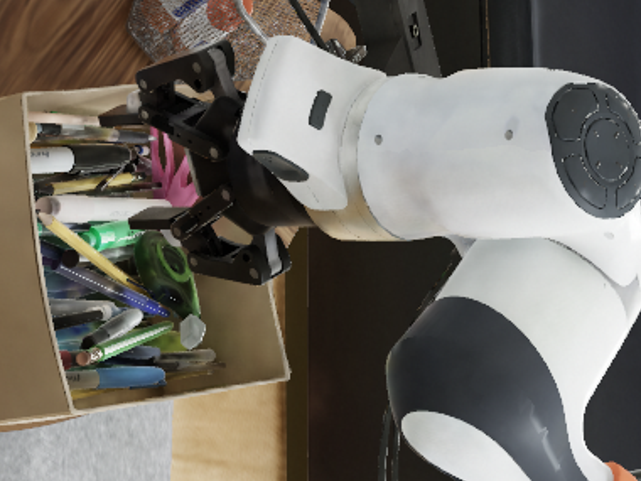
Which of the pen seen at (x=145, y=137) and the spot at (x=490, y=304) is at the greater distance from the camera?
The pen seen at (x=145, y=137) is the more distant one.

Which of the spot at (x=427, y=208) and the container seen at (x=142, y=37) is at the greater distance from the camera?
The container seen at (x=142, y=37) is the more distant one.

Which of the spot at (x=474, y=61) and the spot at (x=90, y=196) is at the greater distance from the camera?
The spot at (x=474, y=61) is the more distant one.

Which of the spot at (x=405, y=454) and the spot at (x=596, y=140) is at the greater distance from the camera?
The spot at (x=405, y=454) is the more distant one.

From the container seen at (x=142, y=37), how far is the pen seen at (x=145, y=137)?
Close to 11 cm.

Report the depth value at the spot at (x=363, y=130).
It's about 125 cm away.

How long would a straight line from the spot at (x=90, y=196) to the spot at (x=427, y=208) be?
Looks like 38 cm.

